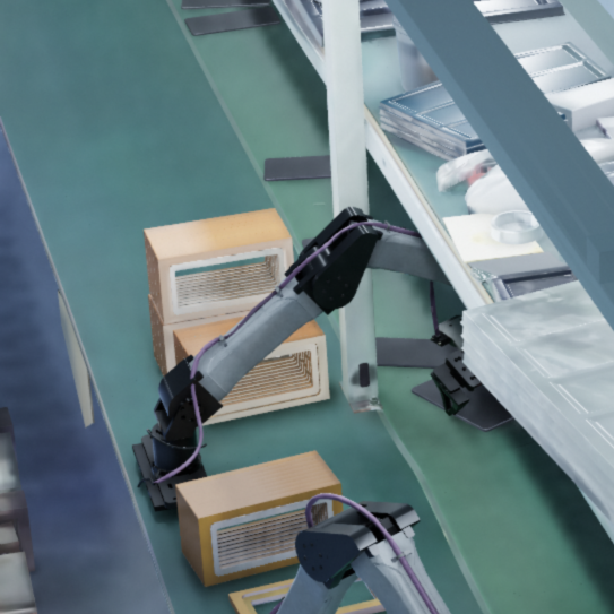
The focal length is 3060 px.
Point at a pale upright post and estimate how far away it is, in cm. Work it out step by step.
Pixel: (338, 44)
Opposite edges: (326, 97), (362, 95)
Span in pixels = sqrt((362 - 326)**2 + (97 - 95)**2) = 36 px
True span ~ 5.3 cm
Distance = focal length * true span / span in pixels = 3060 * 5.3 / 36 = 450.5 cm
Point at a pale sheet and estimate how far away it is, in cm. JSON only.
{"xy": [472, 231], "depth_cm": 394.8}
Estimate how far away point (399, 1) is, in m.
2.612
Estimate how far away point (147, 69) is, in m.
5.675
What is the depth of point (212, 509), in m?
4.055
